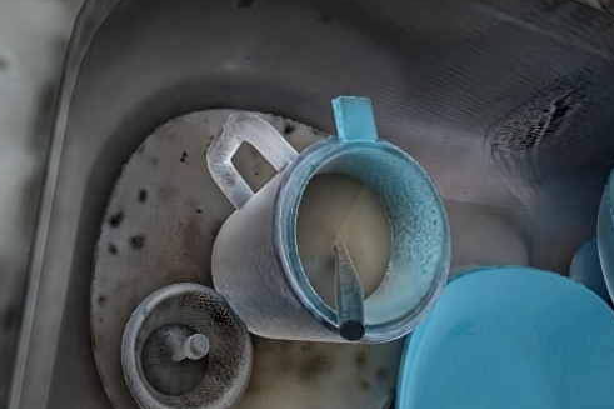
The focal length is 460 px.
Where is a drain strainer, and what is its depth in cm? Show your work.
Pixel: (189, 353)
Edges: (132, 397), (238, 316)
Size in pixels = √((238 − 132)² + (397 − 316)²) = 133 px
Actual size ≈ 5.9 cm
Depth = focal length × actual size ÷ size in pixels = 460 × 5.9 ÷ 133 = 20.4 cm
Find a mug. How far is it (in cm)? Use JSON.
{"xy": [254, 274], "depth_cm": 18.5}
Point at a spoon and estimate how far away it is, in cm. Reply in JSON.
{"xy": [354, 318], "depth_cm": 14.9}
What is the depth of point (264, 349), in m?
0.246
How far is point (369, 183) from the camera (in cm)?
21.7
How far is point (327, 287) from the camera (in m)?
0.200
